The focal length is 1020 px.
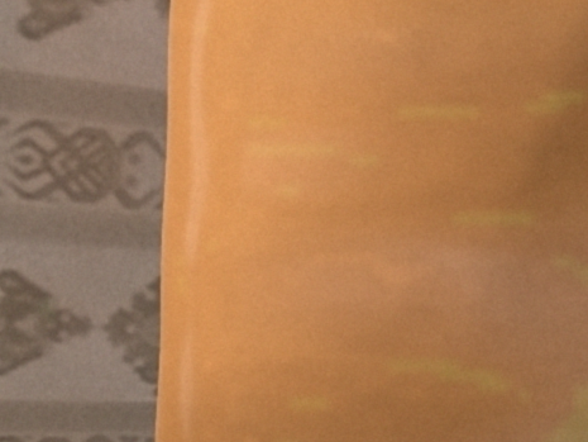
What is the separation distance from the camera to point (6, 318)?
0.420m

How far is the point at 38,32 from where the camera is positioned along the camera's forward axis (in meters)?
0.386

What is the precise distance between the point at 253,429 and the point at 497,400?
0.043 feet

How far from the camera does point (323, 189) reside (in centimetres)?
5.4

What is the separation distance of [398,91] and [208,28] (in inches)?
0.47

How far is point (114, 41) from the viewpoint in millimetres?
396

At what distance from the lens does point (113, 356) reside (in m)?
0.441

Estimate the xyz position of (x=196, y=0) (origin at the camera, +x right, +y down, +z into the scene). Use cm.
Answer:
(-0.5, -1.2, 6.0)

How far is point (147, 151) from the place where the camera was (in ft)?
1.361

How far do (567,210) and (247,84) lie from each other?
0.019m

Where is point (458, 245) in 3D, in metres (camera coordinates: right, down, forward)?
(0.008, 0.001, 0.051)

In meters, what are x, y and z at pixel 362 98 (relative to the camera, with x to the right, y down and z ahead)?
(0.004, -0.006, 0.055)

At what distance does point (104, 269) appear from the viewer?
426 millimetres

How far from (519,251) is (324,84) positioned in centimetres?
1.4

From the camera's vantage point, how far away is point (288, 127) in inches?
2.21

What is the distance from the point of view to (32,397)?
43.6cm
